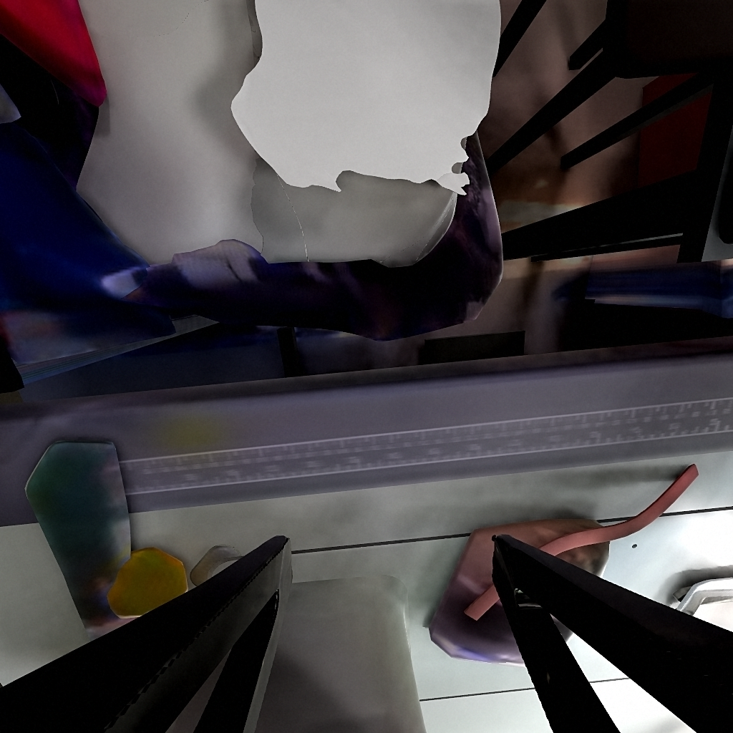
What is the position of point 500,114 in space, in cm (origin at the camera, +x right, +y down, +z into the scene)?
(35.6, -66.7, 75.6)

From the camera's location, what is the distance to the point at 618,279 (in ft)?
2.58

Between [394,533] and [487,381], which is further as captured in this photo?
[394,533]

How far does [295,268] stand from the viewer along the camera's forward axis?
303 mm

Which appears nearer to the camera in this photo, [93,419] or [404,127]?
[93,419]

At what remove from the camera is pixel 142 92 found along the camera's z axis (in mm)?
295

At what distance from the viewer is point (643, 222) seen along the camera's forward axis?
25.8cm

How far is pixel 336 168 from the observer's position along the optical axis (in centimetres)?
22.3

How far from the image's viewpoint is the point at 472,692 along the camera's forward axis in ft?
0.81

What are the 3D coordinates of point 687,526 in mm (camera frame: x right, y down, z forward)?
(229, 114, 203)

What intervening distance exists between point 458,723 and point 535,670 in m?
0.33

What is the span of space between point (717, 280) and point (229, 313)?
0.83m

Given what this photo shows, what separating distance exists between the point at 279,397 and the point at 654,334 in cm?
107.5

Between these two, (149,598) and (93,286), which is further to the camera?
(93,286)

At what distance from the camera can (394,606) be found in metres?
0.20

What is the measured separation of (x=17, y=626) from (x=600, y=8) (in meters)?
1.44

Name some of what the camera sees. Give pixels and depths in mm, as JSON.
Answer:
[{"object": "dark teal cloth", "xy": [65, 494], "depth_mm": 167}]

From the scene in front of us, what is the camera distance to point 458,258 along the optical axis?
363 mm
